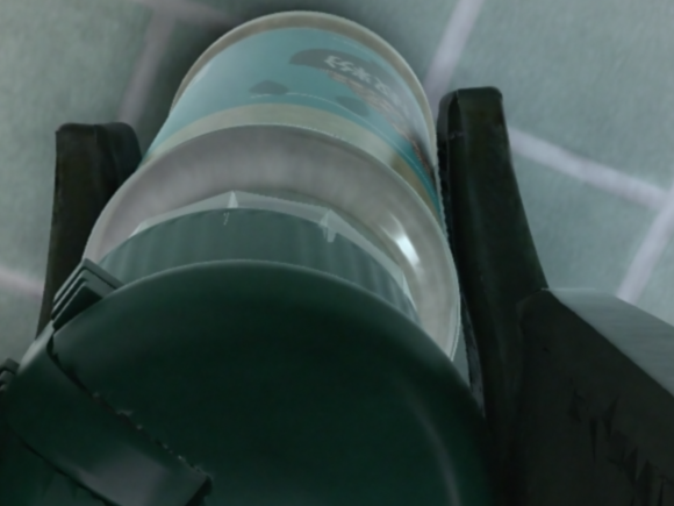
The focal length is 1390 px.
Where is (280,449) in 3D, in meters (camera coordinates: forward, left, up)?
(0.092, 0.004, -0.013)

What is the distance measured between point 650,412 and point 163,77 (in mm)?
138

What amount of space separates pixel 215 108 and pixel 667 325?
0.221 ft

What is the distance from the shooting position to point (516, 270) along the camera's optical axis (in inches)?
5.99

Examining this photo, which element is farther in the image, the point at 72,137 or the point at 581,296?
the point at 72,137

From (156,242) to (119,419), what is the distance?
2.0 centimetres

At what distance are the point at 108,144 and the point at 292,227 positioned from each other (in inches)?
2.23

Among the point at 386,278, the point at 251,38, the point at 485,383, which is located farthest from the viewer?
the point at 251,38

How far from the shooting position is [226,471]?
9.2 centimetres

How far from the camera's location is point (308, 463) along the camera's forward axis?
9.2 centimetres

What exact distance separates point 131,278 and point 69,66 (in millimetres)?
106

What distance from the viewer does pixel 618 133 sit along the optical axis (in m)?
0.202

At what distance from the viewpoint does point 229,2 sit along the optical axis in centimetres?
19.7

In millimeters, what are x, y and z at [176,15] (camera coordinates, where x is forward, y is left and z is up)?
(196, 23, 33)

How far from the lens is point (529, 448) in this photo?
0.096 metres

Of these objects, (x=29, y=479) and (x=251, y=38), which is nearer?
(x=29, y=479)

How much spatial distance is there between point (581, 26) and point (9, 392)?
0.126m

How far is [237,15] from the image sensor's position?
19.7 cm

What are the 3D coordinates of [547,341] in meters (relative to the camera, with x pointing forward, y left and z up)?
(0.091, -0.014, -0.006)

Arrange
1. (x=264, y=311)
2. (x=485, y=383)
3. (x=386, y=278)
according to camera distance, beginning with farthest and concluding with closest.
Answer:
1. (x=485, y=383)
2. (x=386, y=278)
3. (x=264, y=311)

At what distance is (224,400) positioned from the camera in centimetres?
9.1

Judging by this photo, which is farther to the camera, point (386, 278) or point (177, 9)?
point (177, 9)

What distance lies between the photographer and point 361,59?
176 millimetres
